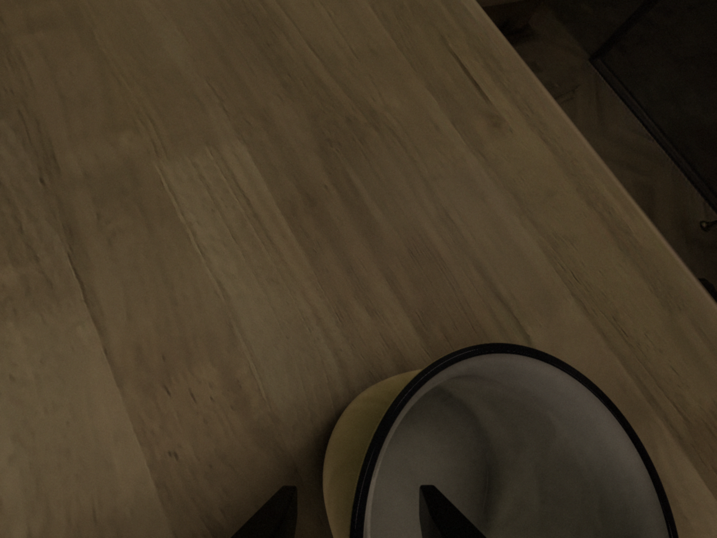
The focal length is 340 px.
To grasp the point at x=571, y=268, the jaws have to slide right.
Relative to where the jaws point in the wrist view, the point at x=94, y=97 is 16 centimeters up.
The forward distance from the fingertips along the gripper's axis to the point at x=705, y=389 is 13 centimeters.
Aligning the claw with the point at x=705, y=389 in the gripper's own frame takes 24 centimeters to the right and 2 centimeters down.
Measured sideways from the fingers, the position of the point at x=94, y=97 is 15 centimeters to the left.
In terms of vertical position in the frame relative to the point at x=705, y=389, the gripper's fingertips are further down.
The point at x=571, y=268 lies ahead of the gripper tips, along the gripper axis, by 14 centimeters.
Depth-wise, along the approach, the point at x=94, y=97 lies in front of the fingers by 10 centimeters.
